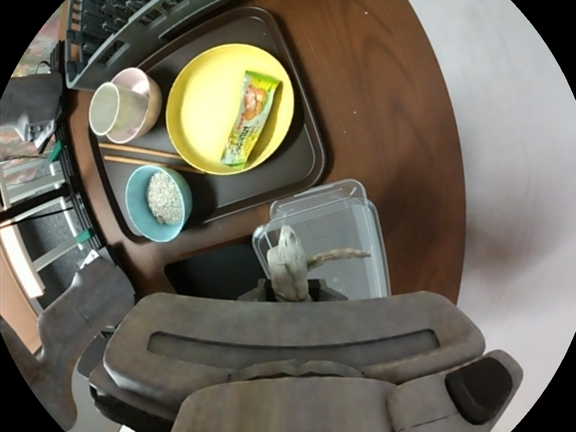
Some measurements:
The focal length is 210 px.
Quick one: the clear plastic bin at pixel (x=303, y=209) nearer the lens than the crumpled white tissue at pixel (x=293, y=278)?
No

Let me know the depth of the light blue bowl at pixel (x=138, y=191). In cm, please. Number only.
29.4

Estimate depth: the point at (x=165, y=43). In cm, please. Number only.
22.5

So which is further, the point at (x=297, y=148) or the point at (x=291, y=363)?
point at (x=297, y=148)

